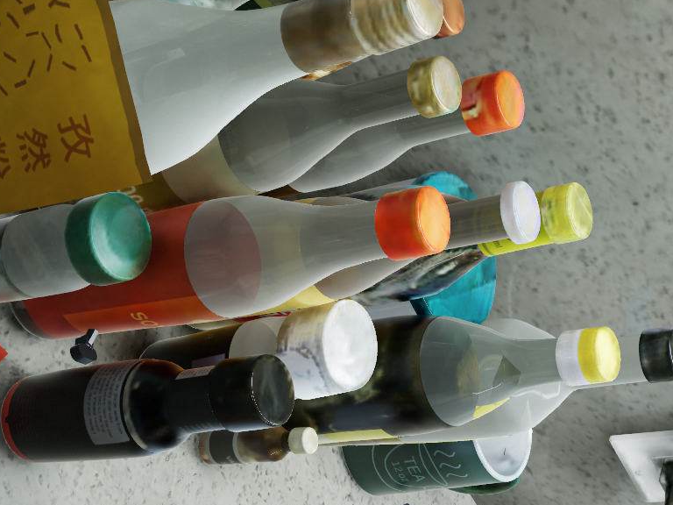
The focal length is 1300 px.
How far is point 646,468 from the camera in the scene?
932 millimetres

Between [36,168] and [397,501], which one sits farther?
[397,501]

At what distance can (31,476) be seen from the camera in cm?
68.2

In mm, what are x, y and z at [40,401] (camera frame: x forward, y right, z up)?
(652, -148, -75)

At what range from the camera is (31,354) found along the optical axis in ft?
2.281

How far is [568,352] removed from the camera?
69.2 centimetres

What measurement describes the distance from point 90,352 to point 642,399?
0.465 meters

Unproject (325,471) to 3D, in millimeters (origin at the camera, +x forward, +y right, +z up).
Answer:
(894, -8, -150)

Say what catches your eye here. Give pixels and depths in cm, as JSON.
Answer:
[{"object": "spice jar", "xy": [13, 245], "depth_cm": 61.1}, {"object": "small black sauce bottle", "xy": [105, 427], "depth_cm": 62.8}]

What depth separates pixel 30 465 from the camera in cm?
68.3

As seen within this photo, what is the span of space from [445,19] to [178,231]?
7.35 inches

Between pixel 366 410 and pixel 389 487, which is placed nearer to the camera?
pixel 366 410

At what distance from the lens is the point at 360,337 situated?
70.2cm

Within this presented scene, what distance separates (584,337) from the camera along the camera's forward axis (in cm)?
69.1

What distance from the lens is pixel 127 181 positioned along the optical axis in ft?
1.805

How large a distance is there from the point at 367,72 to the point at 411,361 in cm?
18.8

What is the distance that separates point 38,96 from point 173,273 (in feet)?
0.350

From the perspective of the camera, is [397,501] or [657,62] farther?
[397,501]
